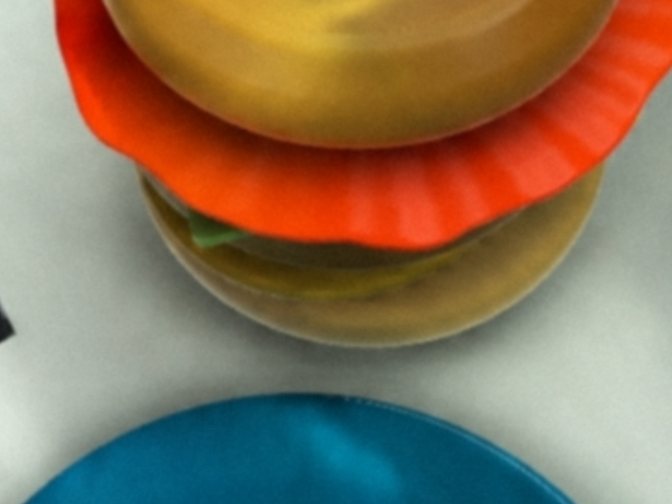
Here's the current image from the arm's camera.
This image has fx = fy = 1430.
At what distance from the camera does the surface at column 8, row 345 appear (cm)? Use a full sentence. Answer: The depth of the surface at column 8, row 345 is 21.2 cm.
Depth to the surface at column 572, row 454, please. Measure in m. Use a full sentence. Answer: The surface at column 572, row 454 appears at a camera distance of 0.202 m.
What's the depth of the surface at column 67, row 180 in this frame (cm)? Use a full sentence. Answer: Looking through the camera, the surface at column 67, row 180 is about 22.6 cm away.
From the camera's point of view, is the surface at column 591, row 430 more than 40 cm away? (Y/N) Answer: N.
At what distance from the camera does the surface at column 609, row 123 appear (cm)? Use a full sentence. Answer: Relative to the camera, the surface at column 609, row 123 sits at a depth of 17.0 cm.
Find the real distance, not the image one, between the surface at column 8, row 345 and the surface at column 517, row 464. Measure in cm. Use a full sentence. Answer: Measured in 3D, the distance from the surface at column 8, row 345 to the surface at column 517, row 464 is 7.7 cm.
